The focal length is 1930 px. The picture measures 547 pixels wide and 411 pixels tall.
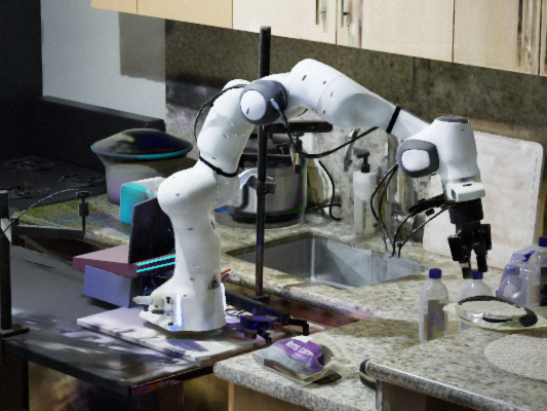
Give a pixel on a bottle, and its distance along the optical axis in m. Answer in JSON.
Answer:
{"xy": [545, 262], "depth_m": 4.327}

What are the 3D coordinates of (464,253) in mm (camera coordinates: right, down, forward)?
(416, 104, 4218)

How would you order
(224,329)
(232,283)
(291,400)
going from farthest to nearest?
(232,283), (224,329), (291,400)

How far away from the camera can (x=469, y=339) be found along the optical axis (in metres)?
4.202

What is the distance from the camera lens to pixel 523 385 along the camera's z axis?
3898mm

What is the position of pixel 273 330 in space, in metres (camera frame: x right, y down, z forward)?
(0.000, 0.305, 4.739)

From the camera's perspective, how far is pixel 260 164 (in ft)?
16.179

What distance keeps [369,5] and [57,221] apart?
1232mm

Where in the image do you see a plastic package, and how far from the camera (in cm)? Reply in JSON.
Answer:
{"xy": [290, 357], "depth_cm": 431.6}

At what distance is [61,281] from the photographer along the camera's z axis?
522.2 cm

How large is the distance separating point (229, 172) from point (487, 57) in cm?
74.0

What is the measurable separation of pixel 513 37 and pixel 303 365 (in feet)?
3.439

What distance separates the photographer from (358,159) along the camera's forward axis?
562.4cm

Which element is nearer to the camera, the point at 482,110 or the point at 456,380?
the point at 456,380

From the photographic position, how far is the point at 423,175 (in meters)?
4.249

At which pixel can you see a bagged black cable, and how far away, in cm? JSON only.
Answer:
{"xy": [487, 309], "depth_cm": 431.9}

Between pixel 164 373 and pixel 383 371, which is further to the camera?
pixel 164 373

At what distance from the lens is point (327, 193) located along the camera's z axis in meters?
5.737

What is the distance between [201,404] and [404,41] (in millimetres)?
1186

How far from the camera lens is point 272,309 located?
4.784 meters
